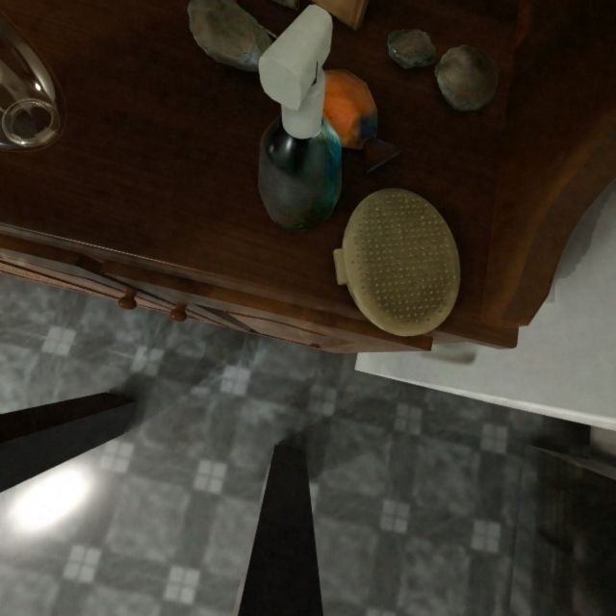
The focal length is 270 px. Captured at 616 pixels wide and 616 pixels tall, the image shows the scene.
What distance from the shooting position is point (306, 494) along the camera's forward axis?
0.65 metres

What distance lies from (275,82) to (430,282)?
159 mm

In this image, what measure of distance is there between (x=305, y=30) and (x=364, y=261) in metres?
0.13

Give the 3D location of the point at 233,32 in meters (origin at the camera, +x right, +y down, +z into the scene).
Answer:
(-0.055, -0.204, 0.198)

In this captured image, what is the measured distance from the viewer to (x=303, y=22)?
11.1 centimetres

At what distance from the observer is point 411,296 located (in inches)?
7.92

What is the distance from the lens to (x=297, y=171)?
16.0 centimetres

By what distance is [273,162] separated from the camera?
161 millimetres

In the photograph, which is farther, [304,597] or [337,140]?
[304,597]

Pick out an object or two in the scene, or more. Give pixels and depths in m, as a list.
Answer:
- grey pebble [417, 53]: 0.227 m
- yellow oval brush [409, 287]: 0.200 m
- spray bottle [296, 200]: 0.178 m
- grey stone [461, 80]: 0.219 m

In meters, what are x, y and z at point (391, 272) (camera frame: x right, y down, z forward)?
(0.063, -0.027, 0.203)

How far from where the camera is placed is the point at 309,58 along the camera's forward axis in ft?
0.36

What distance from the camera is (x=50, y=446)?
61.0 cm

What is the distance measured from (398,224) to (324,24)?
12.6 centimetres

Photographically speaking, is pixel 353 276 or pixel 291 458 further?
pixel 291 458

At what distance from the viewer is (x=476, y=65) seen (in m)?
0.22

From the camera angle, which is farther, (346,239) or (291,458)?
(291,458)

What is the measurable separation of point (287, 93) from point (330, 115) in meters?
0.10
